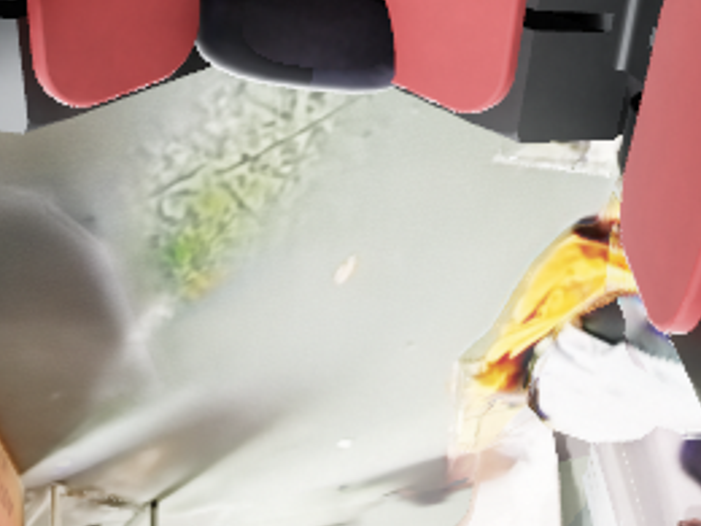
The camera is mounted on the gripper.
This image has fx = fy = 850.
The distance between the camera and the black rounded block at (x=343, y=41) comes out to 12.7 centimetres.
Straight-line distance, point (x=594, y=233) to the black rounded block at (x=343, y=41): 98.7 centimetres.
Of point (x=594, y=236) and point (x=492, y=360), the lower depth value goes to point (x=594, y=236).
